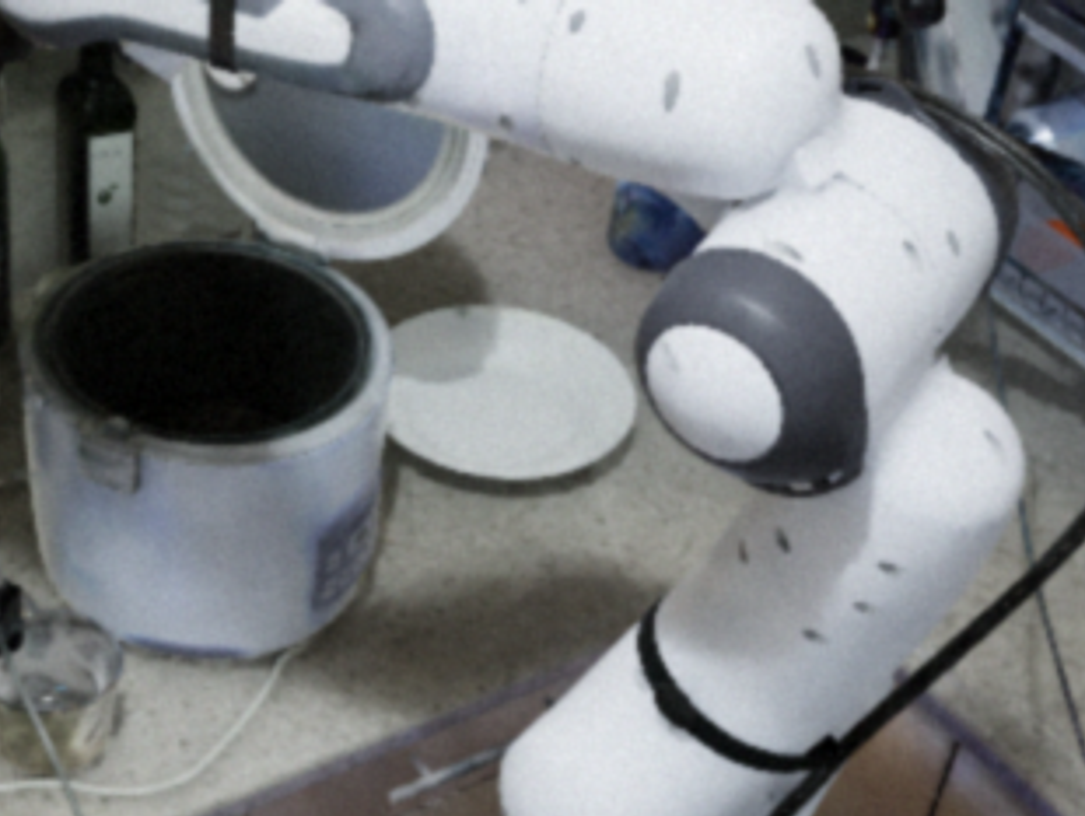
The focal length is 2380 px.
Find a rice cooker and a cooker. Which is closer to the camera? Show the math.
Rice cooker: pixel (180, 369), depth ≈ 188.0 cm
Cooker: pixel (246, 516), depth ≈ 167.5 cm
Compare the depths: 167.5 < 188.0
Closer: cooker
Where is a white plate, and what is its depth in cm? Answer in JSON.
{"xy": [470, 362], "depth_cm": 206.5}
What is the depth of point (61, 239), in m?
2.10
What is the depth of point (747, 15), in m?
1.02
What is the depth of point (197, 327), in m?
1.86
